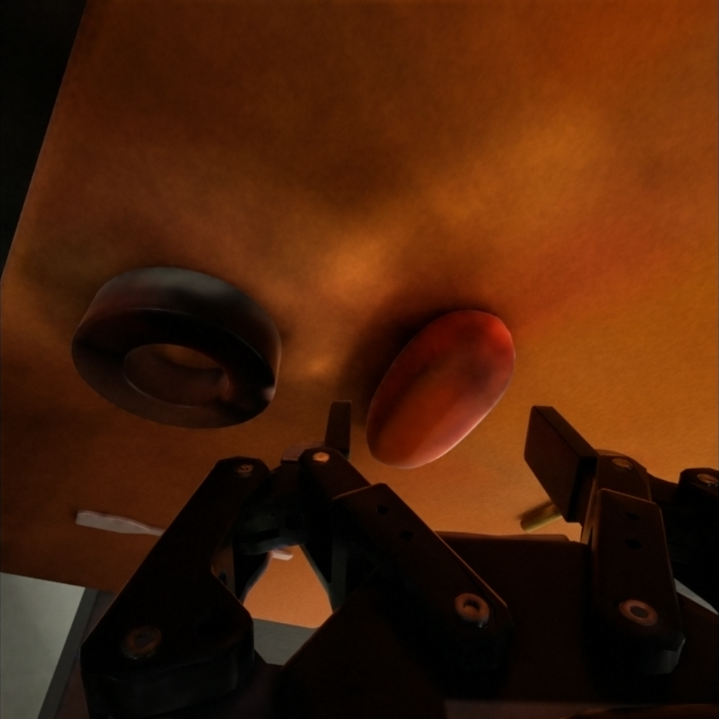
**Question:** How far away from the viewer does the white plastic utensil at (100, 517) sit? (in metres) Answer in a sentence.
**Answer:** The photo places the white plastic utensil at (100, 517) at a depth of 0.299 meters.

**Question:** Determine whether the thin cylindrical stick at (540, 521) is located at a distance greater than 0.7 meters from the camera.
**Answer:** Nope

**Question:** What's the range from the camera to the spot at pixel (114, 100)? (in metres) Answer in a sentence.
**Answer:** The distance between the lens and the spot at pixel (114, 100) is 0.109 meters.

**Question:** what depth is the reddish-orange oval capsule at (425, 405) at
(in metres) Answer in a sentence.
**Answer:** The z-distance from the camera to the reddish-orange oval capsule at (425, 405) is 0.164 meters.

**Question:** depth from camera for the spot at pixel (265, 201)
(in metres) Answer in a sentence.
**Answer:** The estimated depth of the spot at pixel (265, 201) from the camera is 0.128 meters.

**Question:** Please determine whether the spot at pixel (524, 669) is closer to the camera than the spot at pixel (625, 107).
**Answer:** Yep

